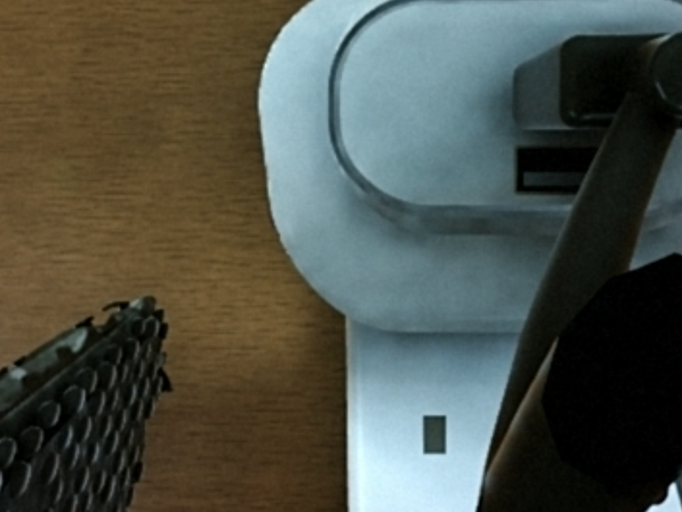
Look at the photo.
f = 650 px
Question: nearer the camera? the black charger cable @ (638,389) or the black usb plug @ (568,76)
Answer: The black charger cable

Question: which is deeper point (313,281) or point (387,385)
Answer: Point (387,385)

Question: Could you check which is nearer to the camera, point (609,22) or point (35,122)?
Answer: Point (609,22)

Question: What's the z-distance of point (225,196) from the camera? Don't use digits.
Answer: Fourteen centimetres

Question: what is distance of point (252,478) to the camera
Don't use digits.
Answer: Fourteen centimetres

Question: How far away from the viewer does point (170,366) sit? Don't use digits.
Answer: Fourteen centimetres

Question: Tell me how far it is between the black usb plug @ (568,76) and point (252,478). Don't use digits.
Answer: Twelve centimetres

